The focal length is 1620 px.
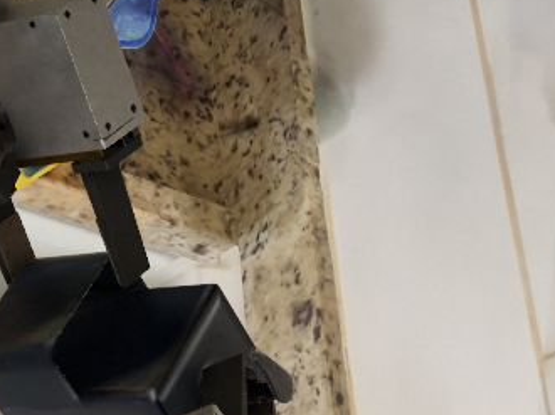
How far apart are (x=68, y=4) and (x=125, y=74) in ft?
0.186

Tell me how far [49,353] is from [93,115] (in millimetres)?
140

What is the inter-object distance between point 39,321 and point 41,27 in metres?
0.176

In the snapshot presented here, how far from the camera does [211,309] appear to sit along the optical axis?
0.977 metres

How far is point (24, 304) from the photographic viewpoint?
984mm

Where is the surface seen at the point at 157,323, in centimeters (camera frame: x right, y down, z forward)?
(-7.1, 6.9, 97.7)

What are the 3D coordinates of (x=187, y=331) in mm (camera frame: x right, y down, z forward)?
(-52, 73, 958)

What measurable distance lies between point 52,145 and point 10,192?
0.121ft

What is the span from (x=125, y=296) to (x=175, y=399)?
99 millimetres

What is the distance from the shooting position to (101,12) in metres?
0.931

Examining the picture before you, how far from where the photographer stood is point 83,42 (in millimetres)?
915

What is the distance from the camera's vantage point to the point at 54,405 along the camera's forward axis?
0.968 metres

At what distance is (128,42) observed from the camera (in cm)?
136.8

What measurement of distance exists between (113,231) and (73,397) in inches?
3.90

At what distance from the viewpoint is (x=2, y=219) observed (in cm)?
101.9

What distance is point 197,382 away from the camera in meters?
0.960

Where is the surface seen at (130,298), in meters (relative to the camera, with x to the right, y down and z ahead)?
(-0.090, 0.056, 1.011)

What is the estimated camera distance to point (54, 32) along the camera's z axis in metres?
0.905
